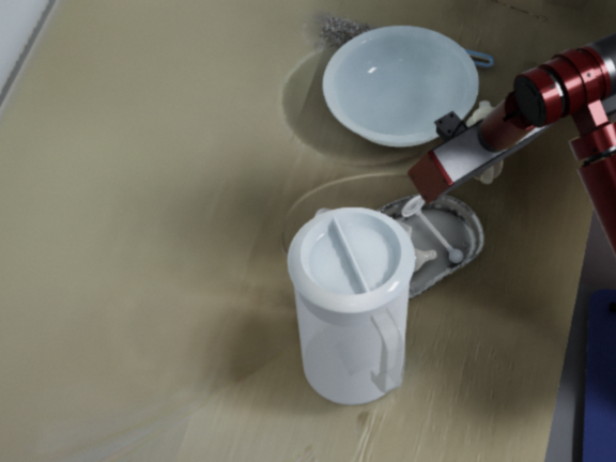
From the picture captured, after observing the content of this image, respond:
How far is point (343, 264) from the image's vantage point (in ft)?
4.854

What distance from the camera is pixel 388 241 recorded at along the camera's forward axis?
1.493 metres

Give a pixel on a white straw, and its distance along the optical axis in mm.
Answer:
(415,202), 1743 mm

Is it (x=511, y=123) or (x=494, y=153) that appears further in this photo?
(x=494, y=153)

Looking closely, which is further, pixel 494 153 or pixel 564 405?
pixel 564 405

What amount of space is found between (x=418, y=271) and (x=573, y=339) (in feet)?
2.895

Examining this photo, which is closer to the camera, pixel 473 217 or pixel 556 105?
pixel 556 105

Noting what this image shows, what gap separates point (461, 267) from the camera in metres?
1.697

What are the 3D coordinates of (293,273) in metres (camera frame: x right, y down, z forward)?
(-0.015, 0.044, 1.468)

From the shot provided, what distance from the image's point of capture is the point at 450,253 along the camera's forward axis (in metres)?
1.711

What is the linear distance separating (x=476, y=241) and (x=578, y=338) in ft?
2.793

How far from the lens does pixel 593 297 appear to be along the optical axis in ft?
8.282

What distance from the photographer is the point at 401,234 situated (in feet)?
4.871

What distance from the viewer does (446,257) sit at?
1.726m

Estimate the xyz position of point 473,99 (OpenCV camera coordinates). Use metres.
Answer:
(0.213, -0.169, 1.797)

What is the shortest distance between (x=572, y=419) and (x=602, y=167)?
45.19 inches

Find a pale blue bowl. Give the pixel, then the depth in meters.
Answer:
(388,72), 1.895 meters

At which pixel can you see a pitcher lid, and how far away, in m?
(335,243), 1.496 m

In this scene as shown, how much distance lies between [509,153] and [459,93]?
0.316 metres

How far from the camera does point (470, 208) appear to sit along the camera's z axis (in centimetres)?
174.8
